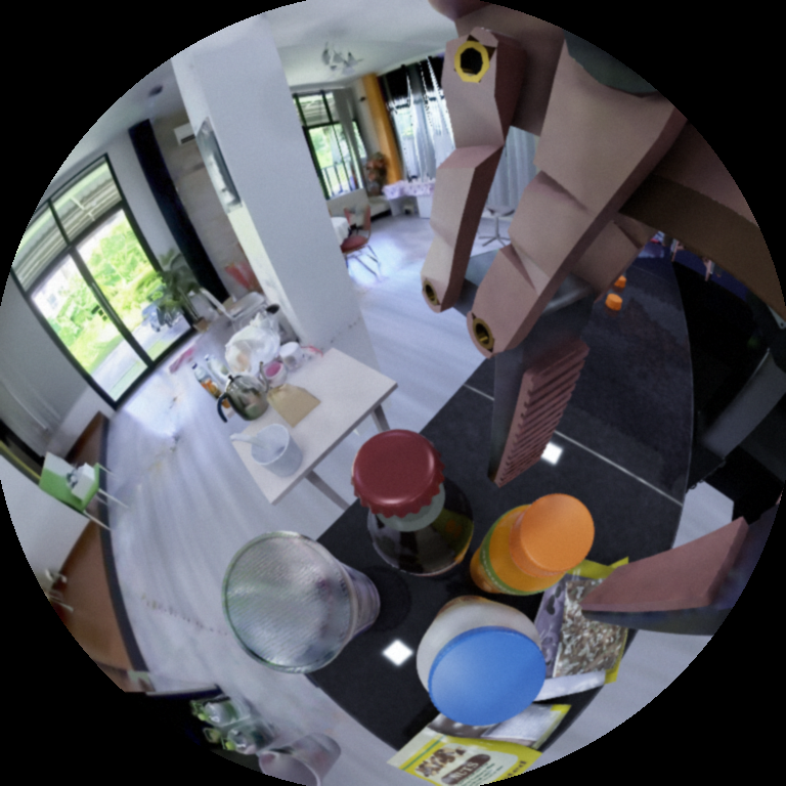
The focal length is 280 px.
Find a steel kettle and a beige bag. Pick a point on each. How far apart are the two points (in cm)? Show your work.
Steel kettle: pixel (244, 393), depth ≈ 89.9 cm
Beige bag: pixel (292, 401), depth ≈ 91.4 cm
Gap in the image plane ≈ 18.9 cm
Depth gap = 91.4 - 89.9 = 1.5 cm
Total distance = sqrt(gap in the image plane^2 + depth gap^2) = sqrt(18.9^2 + 1.5^2) = 19.0 cm
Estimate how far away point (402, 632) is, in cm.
17.6
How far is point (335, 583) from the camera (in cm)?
12.5
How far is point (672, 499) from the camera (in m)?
0.174
